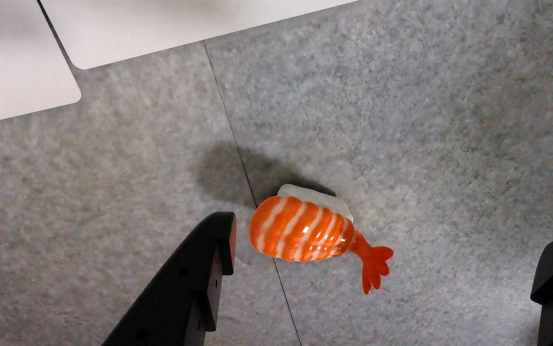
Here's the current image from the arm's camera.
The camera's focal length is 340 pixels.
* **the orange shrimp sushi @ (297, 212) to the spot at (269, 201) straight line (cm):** 1
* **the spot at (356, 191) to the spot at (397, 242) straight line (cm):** 3
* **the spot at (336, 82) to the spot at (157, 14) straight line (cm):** 6
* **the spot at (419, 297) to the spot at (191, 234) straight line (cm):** 14
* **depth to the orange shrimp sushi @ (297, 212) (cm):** 10
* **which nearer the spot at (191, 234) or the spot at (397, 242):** spot at (191, 234)
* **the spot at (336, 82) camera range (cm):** 11
